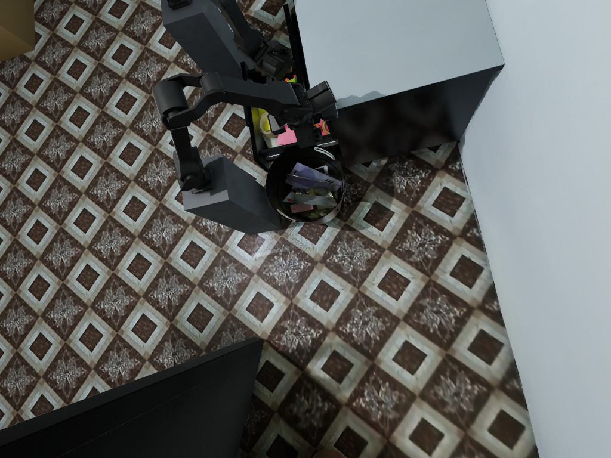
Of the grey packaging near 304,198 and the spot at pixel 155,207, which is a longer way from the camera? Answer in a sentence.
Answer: Of the grey packaging near 304,198 and the spot at pixel 155,207, the one with the larger depth is the spot at pixel 155,207.
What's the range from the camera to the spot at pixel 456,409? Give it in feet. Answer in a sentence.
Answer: From the lens, the spot at pixel 456,409 is about 4.4 ft away.
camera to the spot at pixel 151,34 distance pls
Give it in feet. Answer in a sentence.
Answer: From the lens, the spot at pixel 151,34 is about 6.2 ft away.
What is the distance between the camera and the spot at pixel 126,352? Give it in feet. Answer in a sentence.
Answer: In camera coordinates, the spot at pixel 126,352 has a depth of 5.4 ft.
